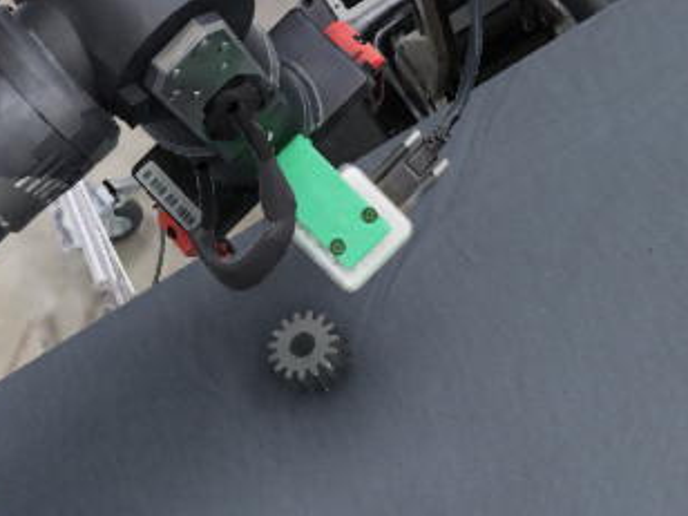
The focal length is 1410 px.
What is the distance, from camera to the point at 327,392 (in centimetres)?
80.5

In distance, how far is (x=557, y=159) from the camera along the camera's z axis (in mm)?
826

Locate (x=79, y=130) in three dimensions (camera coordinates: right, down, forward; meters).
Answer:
(-0.089, -0.043, 0.475)

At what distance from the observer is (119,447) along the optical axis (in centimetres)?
83.1

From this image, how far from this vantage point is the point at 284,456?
2.607ft

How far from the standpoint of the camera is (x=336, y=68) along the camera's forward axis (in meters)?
0.637

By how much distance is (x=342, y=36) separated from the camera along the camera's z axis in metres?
0.657

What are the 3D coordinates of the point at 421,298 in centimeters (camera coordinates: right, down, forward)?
(4.4, 2.3, 81.3)

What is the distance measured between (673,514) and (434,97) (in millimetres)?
839

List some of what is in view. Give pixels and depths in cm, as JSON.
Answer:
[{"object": "planetary gear", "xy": [282, 356], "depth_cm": 79.5}]

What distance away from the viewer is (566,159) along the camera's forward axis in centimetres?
82.4

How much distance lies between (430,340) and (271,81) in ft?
0.960

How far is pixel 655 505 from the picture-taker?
0.718 metres

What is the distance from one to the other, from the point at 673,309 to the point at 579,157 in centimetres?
11.1
